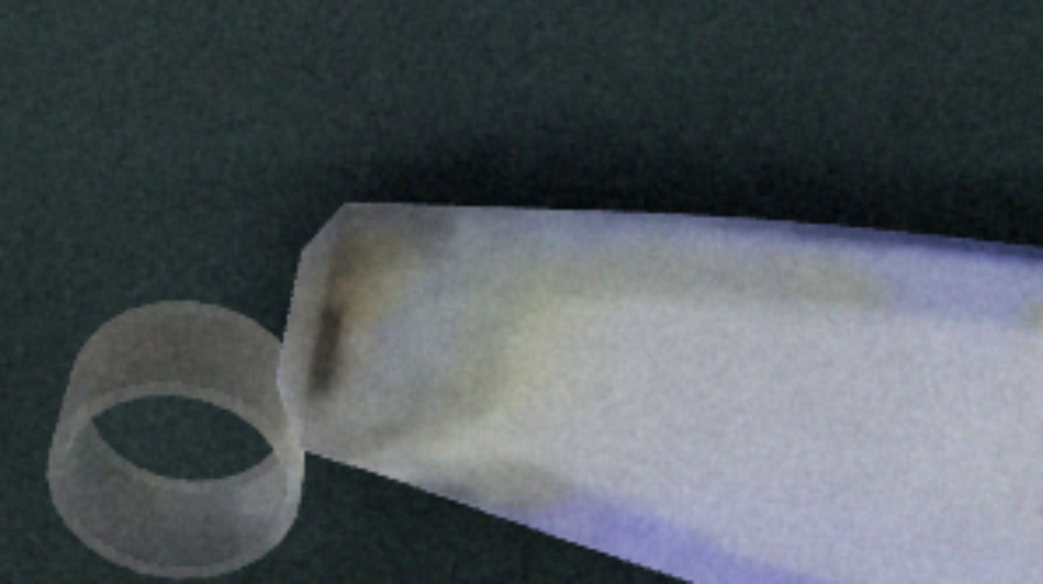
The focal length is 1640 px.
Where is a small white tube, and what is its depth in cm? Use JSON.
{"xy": [908, 403], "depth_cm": 9.1}
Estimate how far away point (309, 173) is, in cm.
10.0
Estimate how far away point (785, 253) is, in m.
0.092
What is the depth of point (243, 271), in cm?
10.5
